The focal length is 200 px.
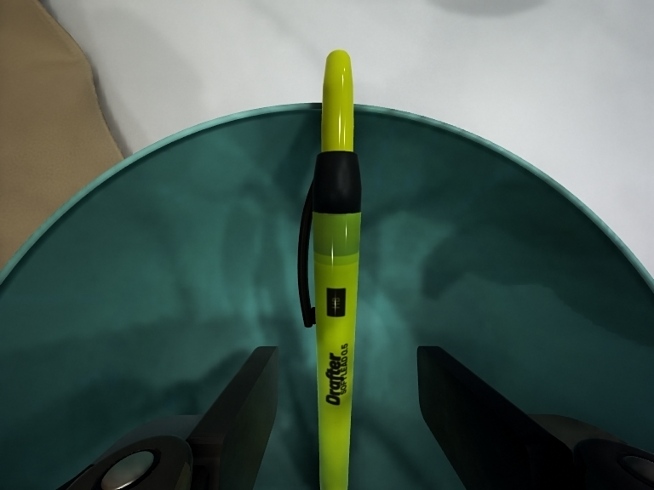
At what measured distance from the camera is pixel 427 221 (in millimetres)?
86

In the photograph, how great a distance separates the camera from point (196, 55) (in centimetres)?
12.7

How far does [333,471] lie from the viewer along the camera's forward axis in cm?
7.4

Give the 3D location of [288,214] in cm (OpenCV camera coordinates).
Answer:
(-1.8, -1.4, 9.5)

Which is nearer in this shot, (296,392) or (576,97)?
(296,392)

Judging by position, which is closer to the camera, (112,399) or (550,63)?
(112,399)

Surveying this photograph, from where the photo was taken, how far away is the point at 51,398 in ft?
0.195

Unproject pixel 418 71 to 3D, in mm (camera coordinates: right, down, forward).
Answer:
(57, -108, 127)

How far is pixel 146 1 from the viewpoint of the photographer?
13.1 cm

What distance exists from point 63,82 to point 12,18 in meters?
0.042

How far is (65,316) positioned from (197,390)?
0.194 feet

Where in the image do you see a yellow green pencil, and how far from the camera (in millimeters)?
(329,193), 47 millimeters

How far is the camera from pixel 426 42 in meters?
0.129

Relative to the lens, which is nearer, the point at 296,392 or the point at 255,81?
the point at 296,392

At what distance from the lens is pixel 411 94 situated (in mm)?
125

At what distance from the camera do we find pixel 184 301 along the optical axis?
91mm

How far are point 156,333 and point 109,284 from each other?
30 mm

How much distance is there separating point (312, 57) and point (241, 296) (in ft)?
0.489
